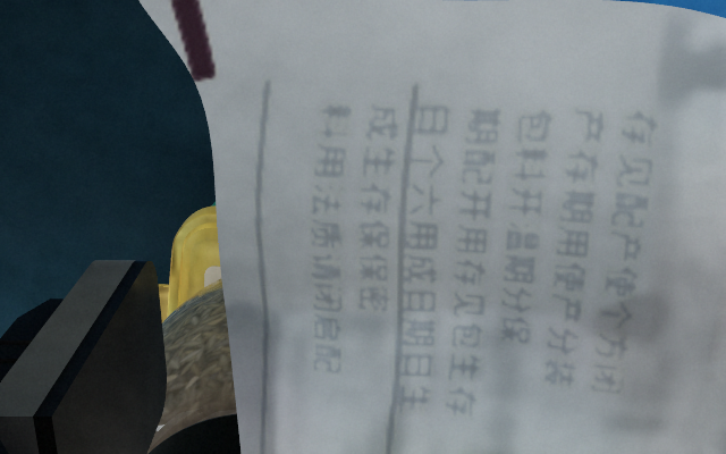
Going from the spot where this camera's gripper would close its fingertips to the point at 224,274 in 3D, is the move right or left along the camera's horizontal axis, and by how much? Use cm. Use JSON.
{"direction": "left", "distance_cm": 3.1}

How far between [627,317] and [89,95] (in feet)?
0.85

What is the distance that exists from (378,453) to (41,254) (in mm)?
260

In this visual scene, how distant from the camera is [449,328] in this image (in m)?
0.10

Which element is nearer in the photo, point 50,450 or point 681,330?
point 50,450

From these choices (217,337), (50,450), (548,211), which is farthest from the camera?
(217,337)

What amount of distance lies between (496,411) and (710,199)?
0.04 metres

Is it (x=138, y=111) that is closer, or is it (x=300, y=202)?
(x=300, y=202)

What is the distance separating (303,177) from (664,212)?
0.131 ft

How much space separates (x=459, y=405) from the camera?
0.10m

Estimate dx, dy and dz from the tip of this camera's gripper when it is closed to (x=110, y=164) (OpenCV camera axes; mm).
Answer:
(-109, -35, 204)

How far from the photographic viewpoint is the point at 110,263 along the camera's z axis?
0.333 feet

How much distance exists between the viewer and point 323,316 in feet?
0.33

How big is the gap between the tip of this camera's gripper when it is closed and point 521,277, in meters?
0.02

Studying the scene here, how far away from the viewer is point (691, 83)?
3.63 inches

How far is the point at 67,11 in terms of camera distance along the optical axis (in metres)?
0.30

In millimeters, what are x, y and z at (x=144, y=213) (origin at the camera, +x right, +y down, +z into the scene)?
(-84, -5, 323)

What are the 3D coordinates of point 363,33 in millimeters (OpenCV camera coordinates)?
(0, -22, 96)

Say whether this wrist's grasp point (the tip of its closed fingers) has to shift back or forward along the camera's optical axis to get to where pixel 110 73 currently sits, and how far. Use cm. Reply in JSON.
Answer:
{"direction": "forward", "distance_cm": 19.3}

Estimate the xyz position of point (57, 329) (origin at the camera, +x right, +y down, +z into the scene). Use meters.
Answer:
(-0.031, 0.011, 0.086)

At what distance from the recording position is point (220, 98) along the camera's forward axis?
97mm

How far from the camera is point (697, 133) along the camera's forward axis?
0.09m

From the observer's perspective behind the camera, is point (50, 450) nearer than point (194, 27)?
Yes

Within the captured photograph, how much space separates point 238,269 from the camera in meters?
0.10

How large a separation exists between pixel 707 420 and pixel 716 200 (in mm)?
27

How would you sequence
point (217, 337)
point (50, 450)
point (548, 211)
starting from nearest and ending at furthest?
point (50, 450) < point (548, 211) < point (217, 337)
